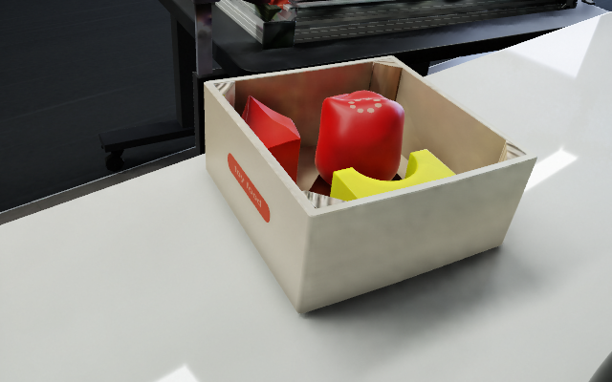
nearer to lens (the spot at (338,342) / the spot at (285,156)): spot at (338,342)
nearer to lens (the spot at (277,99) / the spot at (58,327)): spot at (58,327)
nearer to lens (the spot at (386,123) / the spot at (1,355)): spot at (1,355)
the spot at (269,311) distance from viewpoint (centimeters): 26.9
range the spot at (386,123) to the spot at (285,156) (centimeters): 6.0
